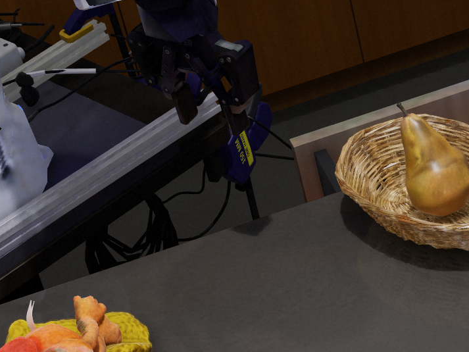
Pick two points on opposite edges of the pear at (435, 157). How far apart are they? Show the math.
Physical size: about 5.9 cm
Edge pixels: (405, 161), (464, 154)
Size in the image = sqrt((464 - 405)^2 + (161 - 154)^2) = 59 px
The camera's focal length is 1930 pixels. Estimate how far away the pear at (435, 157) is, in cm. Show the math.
Distance = focal length * physical size / size in the image = 1930 * 5.9 / 59 = 193.0 cm
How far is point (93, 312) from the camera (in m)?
1.812
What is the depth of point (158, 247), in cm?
235.7
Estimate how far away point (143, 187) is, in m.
2.276
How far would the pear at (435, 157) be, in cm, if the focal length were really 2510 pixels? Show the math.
Distance = focal length * physical size / size in the image = 2510 * 5.9 / 59 = 251.0 cm
